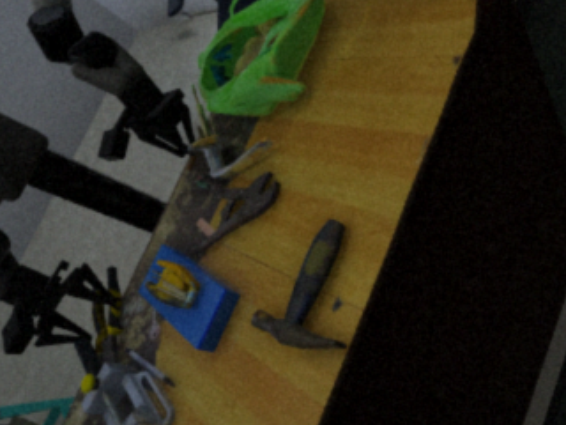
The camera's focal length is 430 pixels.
> is the camera less than 20 cm away from the point at 329,346
no
> Quick one: depth of the chrome door handle at 218,142, in cm? Roughly is fine.
64 cm
> How far into the scene is the locking pliers at 259,200, counting from the camera, in cm? Roughly is fine.
57 cm
> Which is nearer to us in this shot, the point at 221,321 or the green plastic bag at 214,85?
the point at 221,321
> How far from the camera would you say the point at 186,117 is, in cm? Roughly is fine.
68 cm
> The chrome door handle at 218,142 from the locking pliers at 259,200, distance, in cm? Roughly is fine.
13 cm
